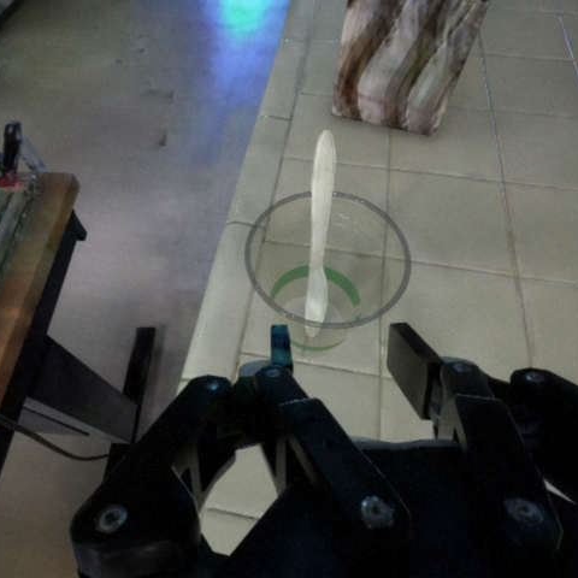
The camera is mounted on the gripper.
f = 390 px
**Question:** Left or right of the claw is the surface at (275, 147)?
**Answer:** Left.

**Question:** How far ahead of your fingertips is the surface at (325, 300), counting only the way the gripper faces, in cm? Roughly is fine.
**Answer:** 12 cm.

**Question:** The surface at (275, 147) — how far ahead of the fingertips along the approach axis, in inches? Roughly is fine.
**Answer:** 12 in.

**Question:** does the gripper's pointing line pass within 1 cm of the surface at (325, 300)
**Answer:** No.

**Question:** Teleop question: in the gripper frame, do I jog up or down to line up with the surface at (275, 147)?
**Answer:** Up.

